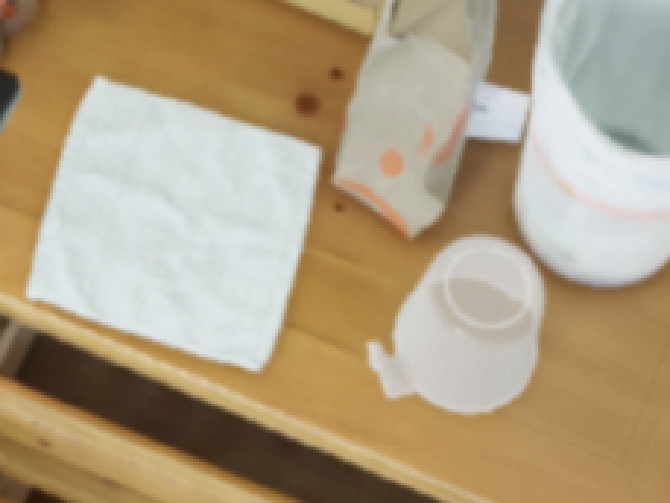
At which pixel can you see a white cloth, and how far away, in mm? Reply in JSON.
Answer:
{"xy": [203, 250], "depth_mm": 2825}

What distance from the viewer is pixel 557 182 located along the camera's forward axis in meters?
2.712

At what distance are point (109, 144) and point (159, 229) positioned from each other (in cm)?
9.5

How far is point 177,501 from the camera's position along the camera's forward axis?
2.916m

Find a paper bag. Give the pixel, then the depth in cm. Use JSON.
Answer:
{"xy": [431, 68], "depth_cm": 266.1}

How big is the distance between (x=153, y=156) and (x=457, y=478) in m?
0.403

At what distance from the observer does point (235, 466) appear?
2998 millimetres

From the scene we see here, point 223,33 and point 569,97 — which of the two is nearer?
point 569,97

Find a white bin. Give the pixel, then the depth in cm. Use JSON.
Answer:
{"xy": [659, 57], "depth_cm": 279.5}

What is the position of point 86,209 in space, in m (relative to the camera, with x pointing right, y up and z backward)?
(-0.222, 0.038, -2.828)

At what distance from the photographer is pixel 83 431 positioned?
2869 mm

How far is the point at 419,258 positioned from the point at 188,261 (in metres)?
0.209

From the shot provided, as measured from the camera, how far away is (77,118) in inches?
112.88

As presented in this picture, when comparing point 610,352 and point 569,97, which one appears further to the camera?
point 610,352

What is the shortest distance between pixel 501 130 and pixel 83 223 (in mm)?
388

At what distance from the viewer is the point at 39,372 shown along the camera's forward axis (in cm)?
301.4

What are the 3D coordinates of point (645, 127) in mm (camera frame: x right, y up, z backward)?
(281, 113, -2888)

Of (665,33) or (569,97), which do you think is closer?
(569,97)

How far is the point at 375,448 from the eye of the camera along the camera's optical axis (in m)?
2.769

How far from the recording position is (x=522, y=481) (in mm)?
2773

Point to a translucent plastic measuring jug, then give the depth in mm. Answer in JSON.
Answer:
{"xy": [478, 317], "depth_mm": 2701}
